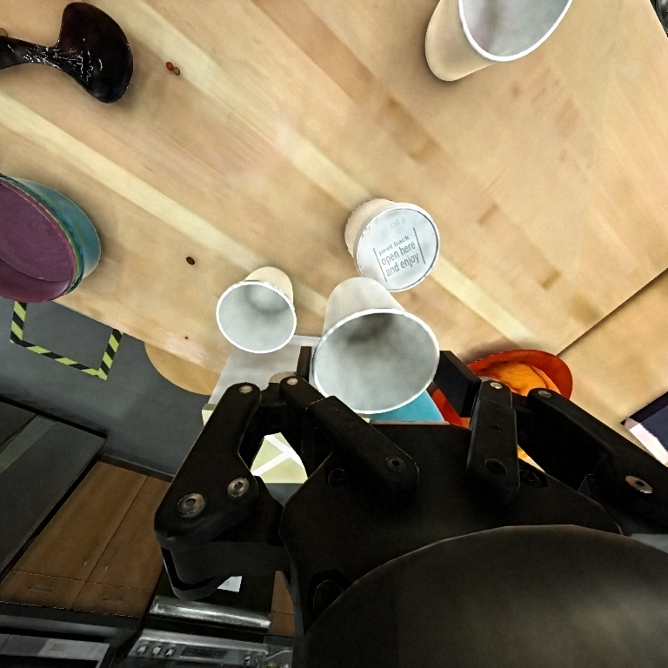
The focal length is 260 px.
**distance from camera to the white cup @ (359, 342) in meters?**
Approx. 0.235 m.

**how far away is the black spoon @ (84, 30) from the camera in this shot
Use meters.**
Approx. 0.214 m.

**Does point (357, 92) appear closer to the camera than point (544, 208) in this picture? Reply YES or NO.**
YES.

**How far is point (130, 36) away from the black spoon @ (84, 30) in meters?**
Approx. 0.033 m.

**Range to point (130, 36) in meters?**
Approx. 0.223 m.

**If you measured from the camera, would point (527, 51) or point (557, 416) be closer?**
Point (557, 416).

